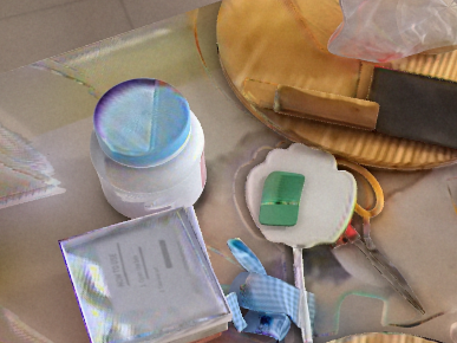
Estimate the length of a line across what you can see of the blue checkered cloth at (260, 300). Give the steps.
Actual size ≈ 6.7 cm
Opposite edges: (237, 331), (277, 278)
Size in pixels = √((277 − 237)² + (331 − 278)²) = 66 px
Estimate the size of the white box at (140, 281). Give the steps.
Actual size ≈ 12.6 cm
Opposite edges: (78, 303), (208, 259)
Size in pixels = √((208 − 78)² + (303 − 259)²) = 137 px
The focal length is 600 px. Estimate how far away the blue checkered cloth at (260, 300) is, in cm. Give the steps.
Depth = focal length × actual size / size in pixels = 600 × 6.7 / 66 = 60.9 cm
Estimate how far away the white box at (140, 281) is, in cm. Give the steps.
Depth = focal length × actual size / size in pixels = 600 × 12.6 / 137 = 55.2 cm
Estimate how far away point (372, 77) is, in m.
0.742
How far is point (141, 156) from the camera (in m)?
0.567
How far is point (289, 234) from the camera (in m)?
0.649
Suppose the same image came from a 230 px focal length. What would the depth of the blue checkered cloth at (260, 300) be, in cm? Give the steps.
Depth = focal length × actual size / size in pixels = 230 × 6.7 / 66 = 23.3 cm
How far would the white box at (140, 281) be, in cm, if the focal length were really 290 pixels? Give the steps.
Depth = focal length × actual size / size in pixels = 290 × 12.6 / 137 = 26.7 cm
